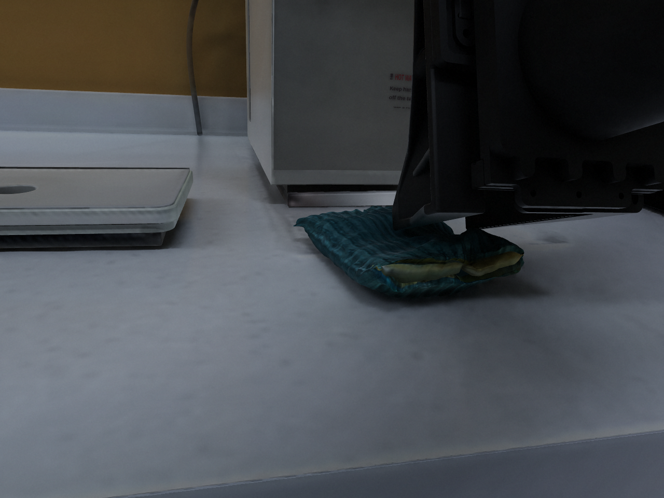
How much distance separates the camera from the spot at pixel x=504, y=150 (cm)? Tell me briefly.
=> Close to 15.3 centimeters.
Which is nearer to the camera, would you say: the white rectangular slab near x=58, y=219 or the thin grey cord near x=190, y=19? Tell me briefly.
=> Going with the white rectangular slab.
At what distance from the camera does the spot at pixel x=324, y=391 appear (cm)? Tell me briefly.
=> Estimated at 15.7 centimeters.
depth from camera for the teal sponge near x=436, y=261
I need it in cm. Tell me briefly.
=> It's roughly 20.5 centimeters from the lens.
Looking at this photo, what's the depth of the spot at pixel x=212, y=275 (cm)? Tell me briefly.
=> It's about 23.6 centimeters away.
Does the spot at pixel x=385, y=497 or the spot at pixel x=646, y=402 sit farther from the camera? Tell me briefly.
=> Farther: the spot at pixel x=646, y=402
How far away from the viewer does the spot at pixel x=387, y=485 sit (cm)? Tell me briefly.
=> About 13.2 centimeters.
